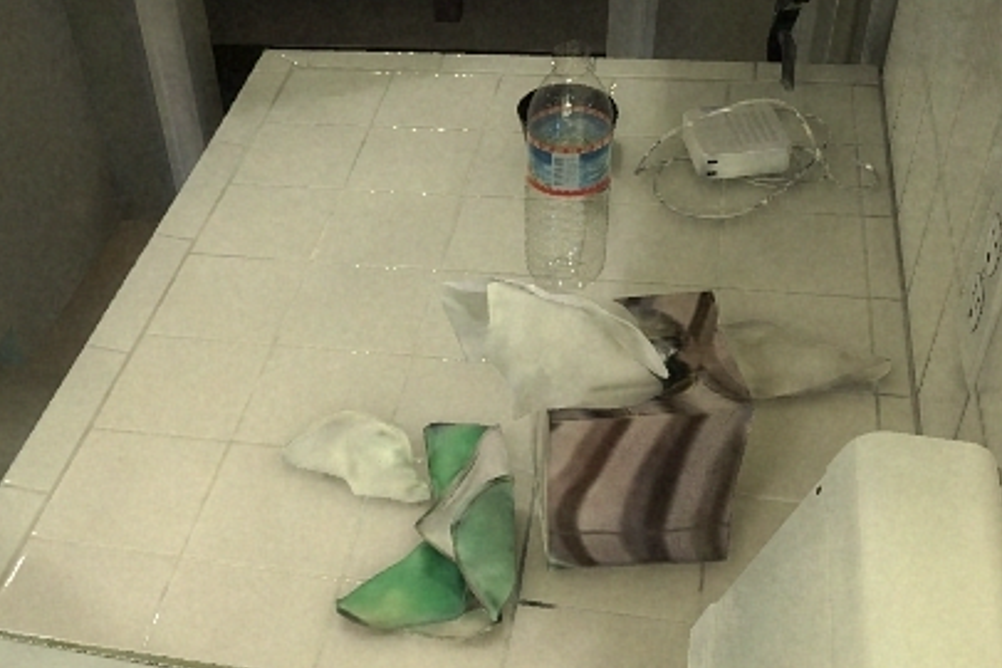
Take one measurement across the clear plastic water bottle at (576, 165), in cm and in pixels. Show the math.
Real size ≈ 6.1 cm
Edges: (527, 164), (610, 167)
Size in pixels = √((610 - 527)² + (167 - 164)²) = 83 px
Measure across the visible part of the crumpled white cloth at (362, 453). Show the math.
Real size ≈ 5.5 cm
Edges: (351, 488), (375, 415)
Size in pixels = √((375 - 351)² + (488 - 415)²) = 77 px
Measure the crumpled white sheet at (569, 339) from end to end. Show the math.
Real size ≈ 10.5 cm
Edges: (462, 352), (642, 331)
Size in pixels = √((642 - 462)² + (352 - 331)²) = 181 px
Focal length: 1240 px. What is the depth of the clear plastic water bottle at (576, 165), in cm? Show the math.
Depth = focal length · real size / size in pixels = 1240 · 6.1 / 83 = 91.1 cm
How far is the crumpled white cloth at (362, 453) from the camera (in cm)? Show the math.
Depth = focal length · real size / size in pixels = 1240 · 5.5 / 77 = 88.6 cm
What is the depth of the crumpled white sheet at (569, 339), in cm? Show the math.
Depth = focal length · real size / size in pixels = 1240 · 10.5 / 181 = 71.9 cm
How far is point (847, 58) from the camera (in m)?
2.057
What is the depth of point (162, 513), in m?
0.848
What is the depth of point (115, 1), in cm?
242.4
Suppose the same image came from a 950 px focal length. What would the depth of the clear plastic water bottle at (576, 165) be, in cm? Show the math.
Depth = focal length · real size / size in pixels = 950 · 6.1 / 83 = 69.8 cm
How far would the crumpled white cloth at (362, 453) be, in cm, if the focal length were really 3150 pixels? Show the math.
Depth = focal length · real size / size in pixels = 3150 · 5.5 / 77 = 225.0 cm
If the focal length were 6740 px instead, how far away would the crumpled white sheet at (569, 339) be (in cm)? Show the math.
Depth = focal length · real size / size in pixels = 6740 · 10.5 / 181 = 391.0 cm
